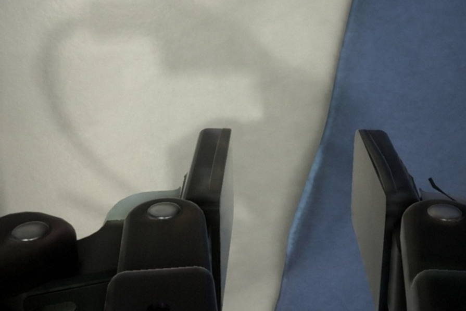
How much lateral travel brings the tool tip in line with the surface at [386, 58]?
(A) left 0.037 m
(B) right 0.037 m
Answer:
(B)
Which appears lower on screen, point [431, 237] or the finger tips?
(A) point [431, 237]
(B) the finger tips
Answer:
(A)
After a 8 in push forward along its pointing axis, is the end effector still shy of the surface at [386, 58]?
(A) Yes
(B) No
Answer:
(B)
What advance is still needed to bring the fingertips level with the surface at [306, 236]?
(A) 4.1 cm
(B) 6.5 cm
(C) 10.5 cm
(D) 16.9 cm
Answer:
(C)
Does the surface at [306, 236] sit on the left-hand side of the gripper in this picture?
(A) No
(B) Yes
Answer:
(A)
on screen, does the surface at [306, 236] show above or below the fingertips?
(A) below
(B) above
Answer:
(A)
